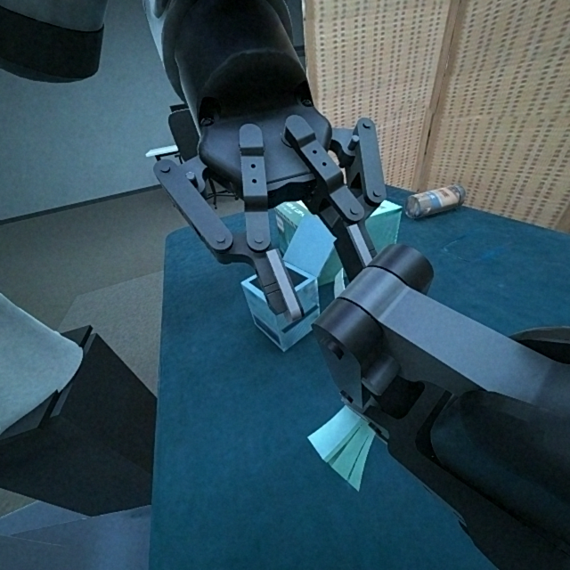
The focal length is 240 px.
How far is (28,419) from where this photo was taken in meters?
0.274

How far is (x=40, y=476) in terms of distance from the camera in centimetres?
33.6

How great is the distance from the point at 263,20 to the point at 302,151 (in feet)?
0.222

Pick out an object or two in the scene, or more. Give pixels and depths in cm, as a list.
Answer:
- flared strip (346, 447): 11.0 cm
- cylindrical container (438, 204): 52.5 cm

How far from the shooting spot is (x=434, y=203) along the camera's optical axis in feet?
1.713

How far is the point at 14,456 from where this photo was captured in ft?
0.983

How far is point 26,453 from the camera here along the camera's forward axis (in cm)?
30.3

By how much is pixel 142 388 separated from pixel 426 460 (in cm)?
55.4

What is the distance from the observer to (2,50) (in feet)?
0.486

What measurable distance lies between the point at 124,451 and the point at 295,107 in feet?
1.664

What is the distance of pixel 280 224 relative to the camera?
45.5cm

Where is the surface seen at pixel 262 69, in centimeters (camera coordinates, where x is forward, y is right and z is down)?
(12.1, -1.2, -11.1)

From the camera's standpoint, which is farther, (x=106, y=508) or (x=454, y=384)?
(x=106, y=508)

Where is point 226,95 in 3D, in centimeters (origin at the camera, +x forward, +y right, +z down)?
(12.8, -3.1, -10.2)

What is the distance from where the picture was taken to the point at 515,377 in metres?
0.032

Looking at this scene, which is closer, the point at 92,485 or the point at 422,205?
the point at 92,485

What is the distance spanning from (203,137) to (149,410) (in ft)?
1.749

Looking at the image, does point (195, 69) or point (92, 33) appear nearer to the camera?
point (195, 69)
